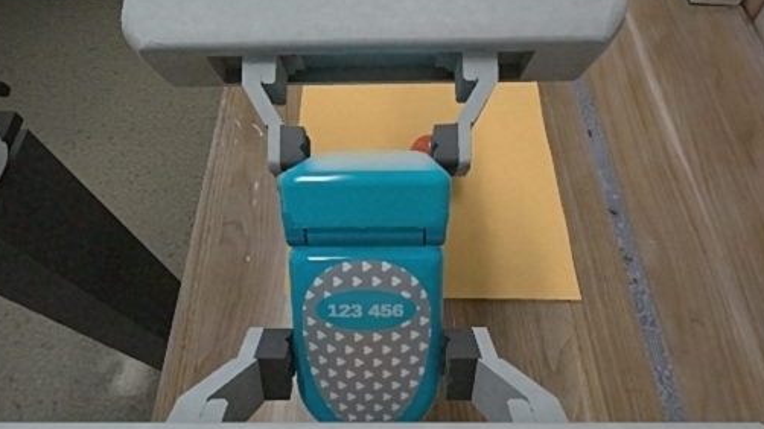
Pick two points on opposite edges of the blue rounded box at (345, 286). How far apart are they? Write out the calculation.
Actual span ≈ 4.8 cm
Edge pixels: (289, 286), (444, 286)
Span in the image = 444 − 289 = 155 px
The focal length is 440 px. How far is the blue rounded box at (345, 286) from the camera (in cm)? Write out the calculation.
Depth = focal length × actual span / span in the image = 440 × 4.8 / 155 = 13.6 cm
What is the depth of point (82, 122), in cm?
167.0
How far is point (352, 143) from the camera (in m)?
0.530
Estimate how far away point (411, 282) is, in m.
0.133
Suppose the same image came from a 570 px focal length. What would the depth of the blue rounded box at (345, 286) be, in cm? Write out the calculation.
Depth = focal length × actual span / span in the image = 570 × 4.8 / 155 = 17.7 cm
